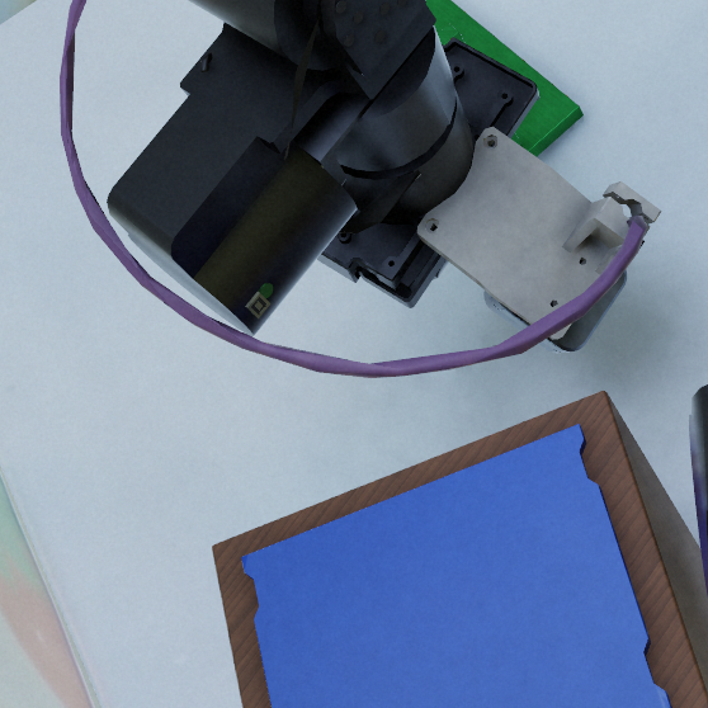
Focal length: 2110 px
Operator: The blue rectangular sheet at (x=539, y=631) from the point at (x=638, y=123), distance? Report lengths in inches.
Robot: about 14.1 in
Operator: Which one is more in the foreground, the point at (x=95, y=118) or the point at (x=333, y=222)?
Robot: the point at (x=333, y=222)
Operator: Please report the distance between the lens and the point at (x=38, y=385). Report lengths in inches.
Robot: about 41.1 in
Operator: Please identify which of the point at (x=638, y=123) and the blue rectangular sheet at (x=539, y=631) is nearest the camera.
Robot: the blue rectangular sheet at (x=539, y=631)
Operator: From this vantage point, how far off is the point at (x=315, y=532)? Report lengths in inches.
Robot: about 29.3 in
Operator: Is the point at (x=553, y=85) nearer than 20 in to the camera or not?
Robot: no
